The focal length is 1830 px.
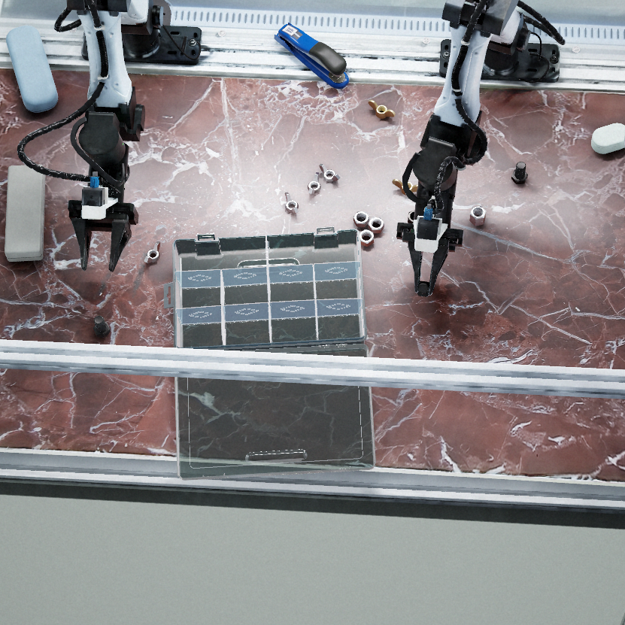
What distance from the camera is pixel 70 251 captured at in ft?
9.721

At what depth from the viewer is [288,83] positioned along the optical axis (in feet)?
10.164

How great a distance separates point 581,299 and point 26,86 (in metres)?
0.987

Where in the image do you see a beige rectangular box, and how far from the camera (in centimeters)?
[28,185], 298.5 centimeters

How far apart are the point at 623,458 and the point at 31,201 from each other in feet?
3.372

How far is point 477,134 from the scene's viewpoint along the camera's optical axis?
2828 millimetres

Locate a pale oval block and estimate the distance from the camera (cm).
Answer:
(613, 140), 299.5 cm

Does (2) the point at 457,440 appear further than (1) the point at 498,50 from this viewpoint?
No

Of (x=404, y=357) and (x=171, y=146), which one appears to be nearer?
(x=404, y=357)

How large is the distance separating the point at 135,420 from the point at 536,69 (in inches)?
35.62

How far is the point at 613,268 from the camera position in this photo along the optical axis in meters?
2.917

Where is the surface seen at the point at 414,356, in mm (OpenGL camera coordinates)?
(158, -69, -2857)

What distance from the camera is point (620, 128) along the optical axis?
9.857 feet

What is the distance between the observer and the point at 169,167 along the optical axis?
303.0 centimetres

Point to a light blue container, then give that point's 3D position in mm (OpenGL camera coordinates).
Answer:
(36, 61), at (-466, 424, -3093)

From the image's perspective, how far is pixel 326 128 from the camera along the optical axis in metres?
3.055

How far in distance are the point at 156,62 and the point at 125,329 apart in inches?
19.91

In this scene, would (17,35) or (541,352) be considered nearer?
(541,352)

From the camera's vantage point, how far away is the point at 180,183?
301.5cm

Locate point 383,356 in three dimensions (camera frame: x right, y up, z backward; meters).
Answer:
(0.112, -0.068, -2.859)
